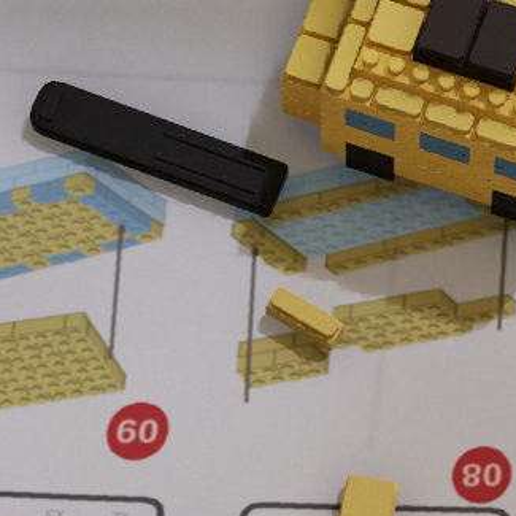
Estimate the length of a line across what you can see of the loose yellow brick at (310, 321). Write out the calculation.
Actual size ≈ 1.2 cm
Endpoints: (271, 298), (339, 338)
Apparent size = sqrt((339 - 271)^2 + (338 - 298)^2) = 79 px
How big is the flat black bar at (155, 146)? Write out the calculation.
Actual size ≈ 4.1 cm
Endpoints: (33, 101), (280, 192)
Apparent size = sqrt((280 - 33)^2 + (192 - 101)^2) = 263 px
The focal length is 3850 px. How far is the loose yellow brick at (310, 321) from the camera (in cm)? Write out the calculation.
Depth = focal length * actual size / apparent size = 3850 * 1.2 / 79 = 58.5 cm
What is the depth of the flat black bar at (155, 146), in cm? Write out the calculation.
Depth = focal length * actual size / apparent size = 3850 * 4.1 / 263 = 60.0 cm
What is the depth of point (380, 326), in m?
0.580
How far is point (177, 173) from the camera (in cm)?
58.5
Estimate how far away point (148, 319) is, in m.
0.580
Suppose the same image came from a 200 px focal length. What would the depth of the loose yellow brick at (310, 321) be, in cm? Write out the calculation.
Depth = focal length * actual size / apparent size = 200 * 1.2 / 79 = 3.0 cm
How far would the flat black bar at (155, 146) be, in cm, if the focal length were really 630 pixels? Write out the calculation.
Depth = focal length * actual size / apparent size = 630 * 4.1 / 263 = 9.8 cm
